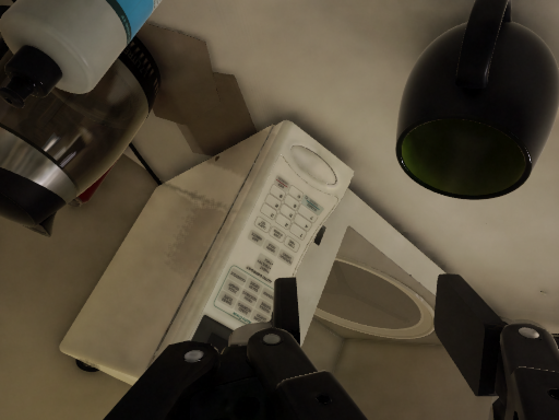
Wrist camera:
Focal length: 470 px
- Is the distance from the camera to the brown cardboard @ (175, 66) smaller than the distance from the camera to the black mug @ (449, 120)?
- Nope
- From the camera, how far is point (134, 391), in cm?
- Around 9.6 cm.
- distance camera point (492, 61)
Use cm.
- The depth is 29.6 cm.
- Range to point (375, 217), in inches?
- Estimated at 23.6 in.
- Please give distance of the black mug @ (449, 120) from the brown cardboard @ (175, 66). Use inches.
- They're about 12.1 in apart.
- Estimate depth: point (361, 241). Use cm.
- The depth is 59.1 cm.
